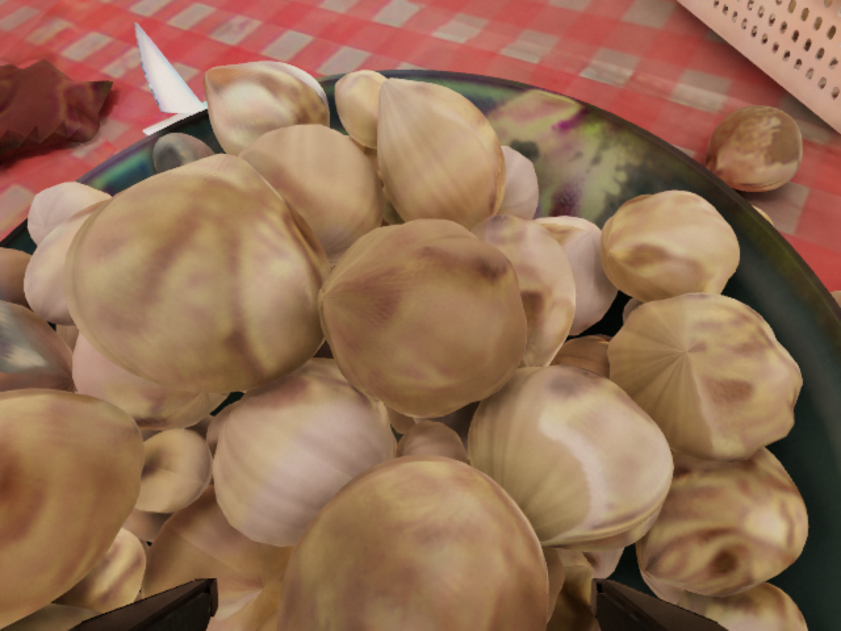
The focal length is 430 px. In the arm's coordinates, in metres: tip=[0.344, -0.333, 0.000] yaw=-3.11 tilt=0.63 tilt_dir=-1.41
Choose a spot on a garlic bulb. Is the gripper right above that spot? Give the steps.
Garlic bulb: pixel (440, 149)
Spot straight below the gripper: (420, 581)
Offset right in the image ≈ 0.009 m
Offset up in the image ≈ 0.098 m
Image right, in the arm's axes = (cos(yaw), sin(yaw)) = (cos(-3.11), sin(-3.11)) = (-1.000, -0.032)
Image up, in the arm's axes = (-sin(yaw), cos(yaw)) = (0.032, -1.000)
Move = offset right × image right + offset up × image up = 0.009 × (-1.000, -0.032) + 0.098 × (0.032, -1.000) = (-0.006, -0.098) m
New position = tip + move = (0.344, -0.333) + (-0.006, -0.098) = (0.338, -0.431) m
Length of the move = √((-0.006)² + (-0.098)²) = 0.098 m
Lined up (within 0.02 m)? 0.098 ≥ 0.02, so no
